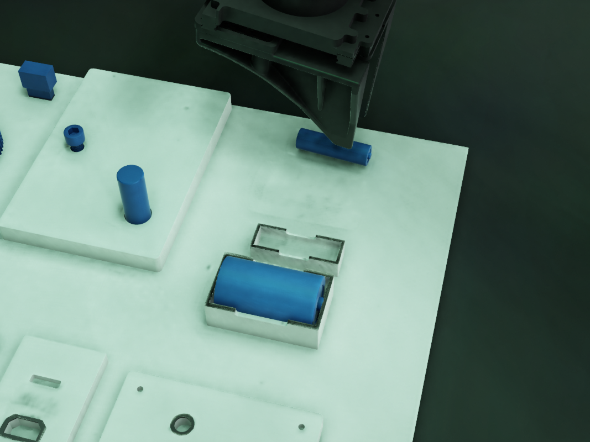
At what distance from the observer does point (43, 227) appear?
56.6 centimetres

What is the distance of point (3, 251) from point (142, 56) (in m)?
0.201

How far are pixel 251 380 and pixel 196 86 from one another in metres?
0.253

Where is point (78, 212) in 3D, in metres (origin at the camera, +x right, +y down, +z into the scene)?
(-0.134, -0.005, 0.574)

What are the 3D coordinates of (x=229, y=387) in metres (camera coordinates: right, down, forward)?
(-0.036, 0.092, 0.511)

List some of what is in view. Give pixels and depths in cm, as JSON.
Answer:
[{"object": "small blue block", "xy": [43, 74], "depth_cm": 63.9}, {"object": "small blue cylinder", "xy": [77, 137], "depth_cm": 59.6}, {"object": "thin blue rod", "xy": [317, 146], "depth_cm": 61.5}, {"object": "blue peg", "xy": [130, 198], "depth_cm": 55.0}, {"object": "thick blue cylinder", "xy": [280, 285], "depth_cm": 51.6}]

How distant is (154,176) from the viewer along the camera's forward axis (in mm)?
593

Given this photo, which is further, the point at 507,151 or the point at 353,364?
the point at 507,151

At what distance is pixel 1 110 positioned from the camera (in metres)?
0.652

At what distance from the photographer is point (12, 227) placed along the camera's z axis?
0.566 metres

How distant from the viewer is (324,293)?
0.543 metres

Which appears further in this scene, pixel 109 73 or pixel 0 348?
pixel 109 73

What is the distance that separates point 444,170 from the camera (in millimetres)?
615

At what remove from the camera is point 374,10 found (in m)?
0.529

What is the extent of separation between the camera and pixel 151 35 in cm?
71.4

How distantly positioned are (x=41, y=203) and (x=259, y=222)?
137 mm

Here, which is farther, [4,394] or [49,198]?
[49,198]

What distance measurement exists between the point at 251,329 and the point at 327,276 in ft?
0.175
